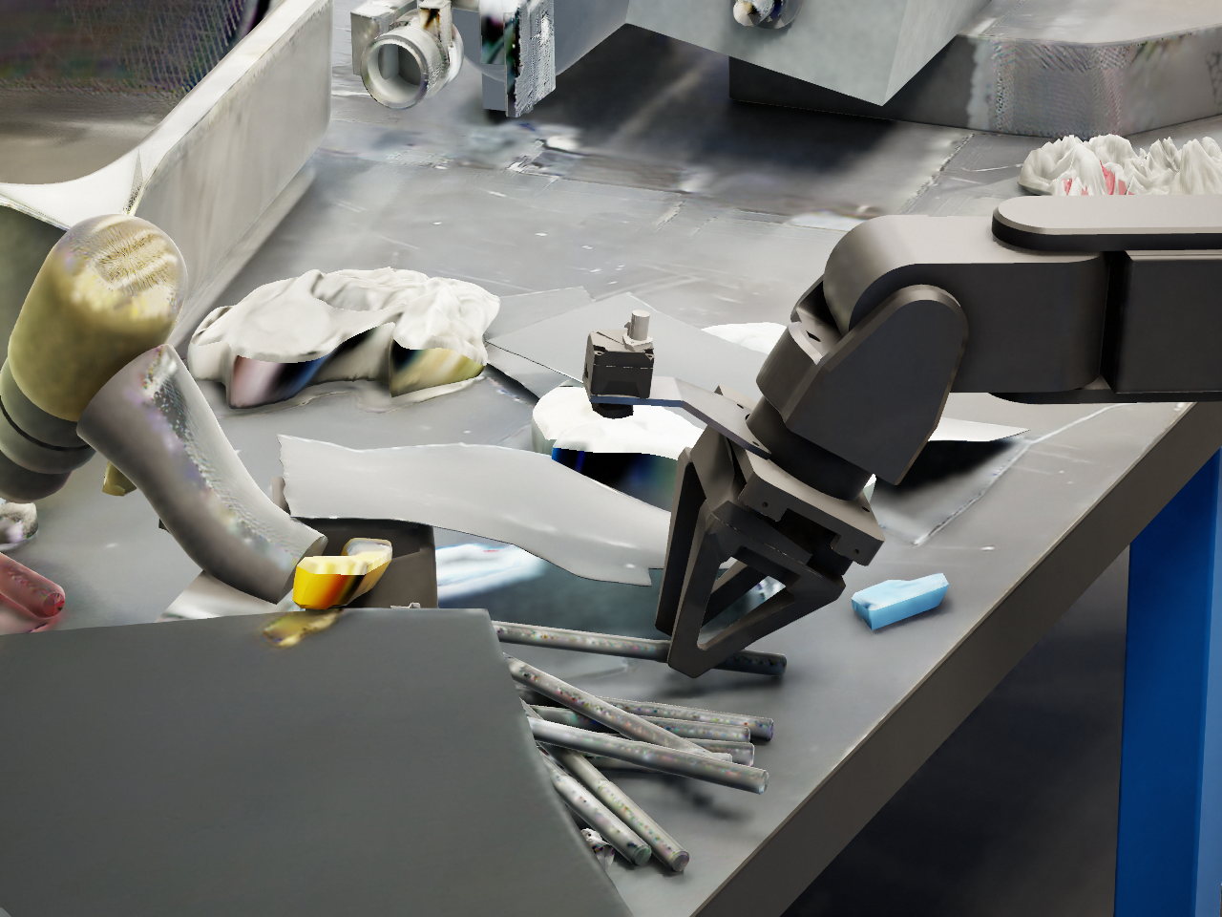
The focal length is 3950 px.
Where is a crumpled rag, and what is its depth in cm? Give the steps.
Location: (445, 321)
Opposite edges: (188, 346), (491, 322)
Size in pixels = sqrt((491 - 188)**2 + (346 - 322)**2) = 304 px
Real size ~ 15.5 cm
Depth = focal length * real size / size in pixels = 3950 * 15.5 / 304 = 201.4 cm
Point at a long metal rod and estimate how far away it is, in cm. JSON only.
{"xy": [660, 653], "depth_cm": 167.6}
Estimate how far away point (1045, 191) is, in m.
2.219
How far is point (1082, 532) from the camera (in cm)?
183.8
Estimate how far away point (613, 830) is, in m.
1.552
